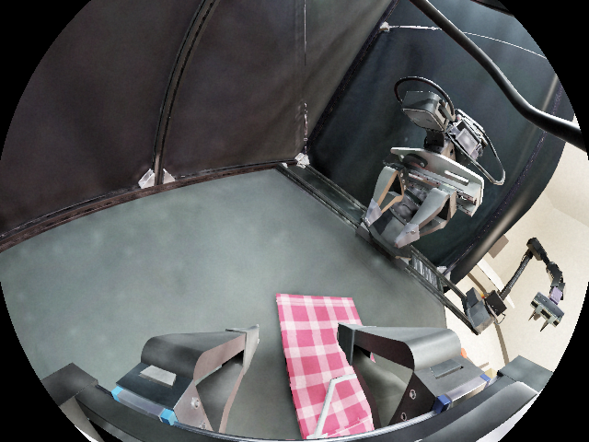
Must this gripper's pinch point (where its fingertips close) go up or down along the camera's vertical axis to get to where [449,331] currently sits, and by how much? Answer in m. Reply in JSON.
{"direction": "up", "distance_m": 0.030}

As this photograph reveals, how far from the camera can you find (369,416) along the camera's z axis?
17.2cm

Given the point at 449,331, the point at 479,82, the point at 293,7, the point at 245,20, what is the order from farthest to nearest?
the point at 479,82 > the point at 293,7 > the point at 245,20 > the point at 449,331

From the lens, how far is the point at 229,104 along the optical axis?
0.370 metres

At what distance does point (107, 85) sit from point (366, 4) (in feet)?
2.411

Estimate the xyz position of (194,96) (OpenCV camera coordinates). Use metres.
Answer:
(-0.176, -0.220, 0.290)

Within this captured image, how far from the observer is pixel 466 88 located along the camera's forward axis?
433 millimetres

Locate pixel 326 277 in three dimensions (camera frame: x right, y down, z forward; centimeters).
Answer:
(6.1, 10.9, 38.6)

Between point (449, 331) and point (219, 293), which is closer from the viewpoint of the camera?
point (449, 331)

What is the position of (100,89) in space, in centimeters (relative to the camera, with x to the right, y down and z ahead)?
(-25.6, -17.3, 14.6)

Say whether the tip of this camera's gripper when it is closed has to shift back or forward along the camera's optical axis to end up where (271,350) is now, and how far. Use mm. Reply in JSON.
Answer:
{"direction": "forward", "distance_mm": 112}

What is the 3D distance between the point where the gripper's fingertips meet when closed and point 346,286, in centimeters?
29.9

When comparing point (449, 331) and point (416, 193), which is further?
point (416, 193)

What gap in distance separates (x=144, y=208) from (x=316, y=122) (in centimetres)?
66.1

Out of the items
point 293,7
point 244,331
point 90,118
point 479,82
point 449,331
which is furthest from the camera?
point 479,82

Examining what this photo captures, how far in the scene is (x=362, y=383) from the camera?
7.4 centimetres

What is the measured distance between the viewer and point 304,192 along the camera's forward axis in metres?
0.636

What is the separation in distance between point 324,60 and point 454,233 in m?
0.748

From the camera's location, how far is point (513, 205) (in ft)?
1.526

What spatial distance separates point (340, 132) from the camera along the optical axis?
715mm

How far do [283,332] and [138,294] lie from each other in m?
0.197

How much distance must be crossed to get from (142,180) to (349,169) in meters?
0.690

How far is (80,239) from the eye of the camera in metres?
0.185

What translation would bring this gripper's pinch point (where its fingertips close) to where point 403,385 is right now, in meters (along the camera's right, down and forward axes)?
(0.046, 0.006, -0.054)

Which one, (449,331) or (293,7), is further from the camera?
(293,7)

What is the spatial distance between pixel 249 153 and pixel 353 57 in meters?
0.539

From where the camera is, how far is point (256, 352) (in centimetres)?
21.9
